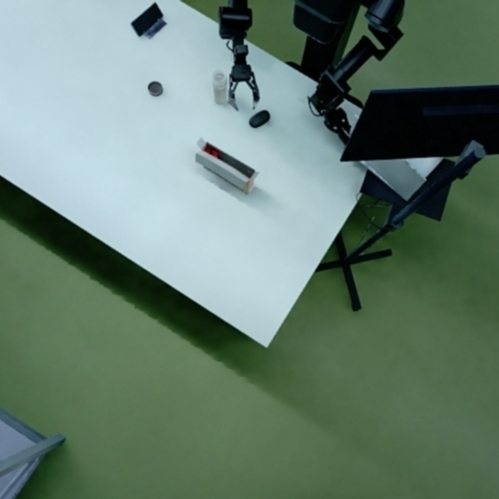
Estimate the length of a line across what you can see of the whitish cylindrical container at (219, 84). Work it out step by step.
Physical span ≈ 15.4 cm
Endpoints: (218, 70), (221, 104)
Apparent span = √((221 - 218)² + (104 - 70)²) = 34 px
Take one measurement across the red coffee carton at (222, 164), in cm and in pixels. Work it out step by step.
Physical span ≈ 26.2 cm
Endpoints: (199, 151), (253, 183)
Apparent span = √((253 - 199)² + (183 - 151)²) = 63 px
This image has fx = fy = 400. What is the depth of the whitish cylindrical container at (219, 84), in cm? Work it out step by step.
Depth = focal length × physical span / apparent span = 400 × 15.4 / 34 = 181.2 cm
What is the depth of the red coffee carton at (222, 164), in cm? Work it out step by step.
Depth = focal length × physical span / apparent span = 400 × 26.2 / 63 = 166.3 cm
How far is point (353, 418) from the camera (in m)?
2.387
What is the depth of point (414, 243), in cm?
261.8
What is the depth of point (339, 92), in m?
1.639
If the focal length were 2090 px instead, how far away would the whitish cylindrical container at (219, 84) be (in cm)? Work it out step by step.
Depth = focal length × physical span / apparent span = 2090 × 15.4 / 34 = 946.6 cm
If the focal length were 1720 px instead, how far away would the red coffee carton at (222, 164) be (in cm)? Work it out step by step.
Depth = focal length × physical span / apparent span = 1720 × 26.2 / 63 = 715.3 cm
